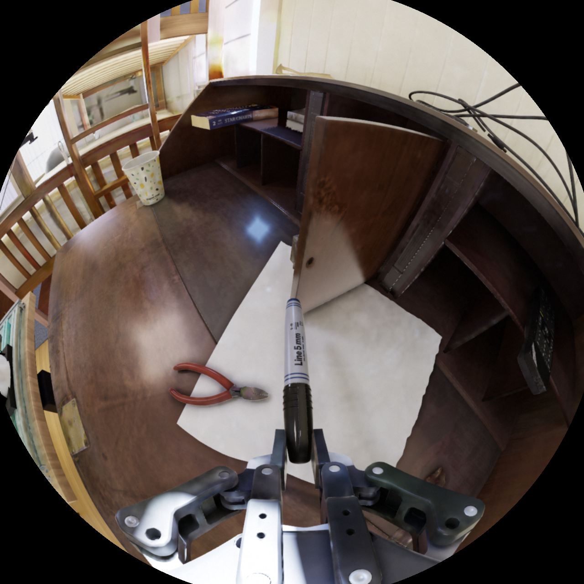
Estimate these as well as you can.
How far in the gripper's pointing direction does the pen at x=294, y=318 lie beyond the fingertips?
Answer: 5.4cm in the pointing direction.
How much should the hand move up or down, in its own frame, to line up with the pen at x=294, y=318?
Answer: Move the gripper 7.9cm up.
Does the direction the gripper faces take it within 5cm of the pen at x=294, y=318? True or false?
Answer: false
